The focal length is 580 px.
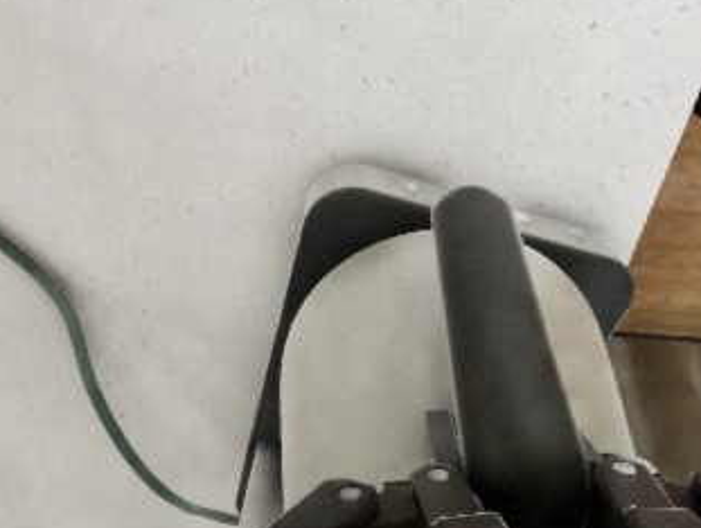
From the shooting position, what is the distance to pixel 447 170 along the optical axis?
0.966ft

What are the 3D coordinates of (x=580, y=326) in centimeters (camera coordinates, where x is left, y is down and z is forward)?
(-9.3, 2.6, 21.7)

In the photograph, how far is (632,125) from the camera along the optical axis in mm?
278

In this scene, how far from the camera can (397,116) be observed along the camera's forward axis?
28.3cm

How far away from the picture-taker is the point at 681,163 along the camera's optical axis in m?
1.232

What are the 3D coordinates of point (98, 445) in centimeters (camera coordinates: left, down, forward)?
(17.1, 13.0, 40.7)

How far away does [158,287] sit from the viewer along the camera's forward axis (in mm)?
338

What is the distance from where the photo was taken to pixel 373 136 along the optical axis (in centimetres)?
28.8

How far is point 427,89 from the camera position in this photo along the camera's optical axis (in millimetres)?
276

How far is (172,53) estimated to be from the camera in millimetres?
275

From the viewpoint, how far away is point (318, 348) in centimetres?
22.3

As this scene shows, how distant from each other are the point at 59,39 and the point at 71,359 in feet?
0.606

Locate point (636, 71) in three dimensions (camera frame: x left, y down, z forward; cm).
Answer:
(-13.4, -8.6, 26.6)
